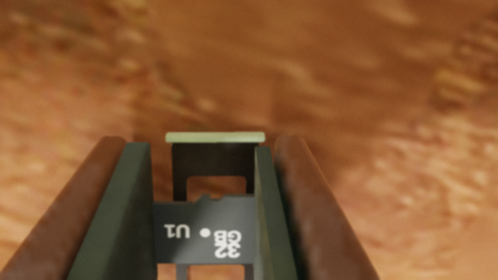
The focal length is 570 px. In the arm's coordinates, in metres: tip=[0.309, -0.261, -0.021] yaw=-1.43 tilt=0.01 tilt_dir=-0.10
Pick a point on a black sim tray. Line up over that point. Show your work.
Black sim tray: at (201, 146)
Spot straight below the gripper: (205, 177)
Gap right in the picture ≈ 0.000 m
Gap up in the picture ≈ 0.006 m
Picture right, in the arm's axes = (cos(yaw), sin(yaw)) = (cos(-1.43), sin(-1.43)) = (0.140, -0.990)
Picture up, in the arm's axes = (-sin(yaw), cos(yaw)) = (0.990, 0.140)
Move = gap right × picture right + gap up × picture up = 0.000 × (0.140, -0.990) + 0.006 × (0.990, 0.140) = (0.006, 0.001) m
New position = tip + move = (0.309, -0.261) + (0.006, 0.001) = (0.315, -0.260) m
Distance to move = √(0.006² + 0.001²) = 0.006 m
Lined up already (within 0.02 m)? 0.006 < 0.02, so yes
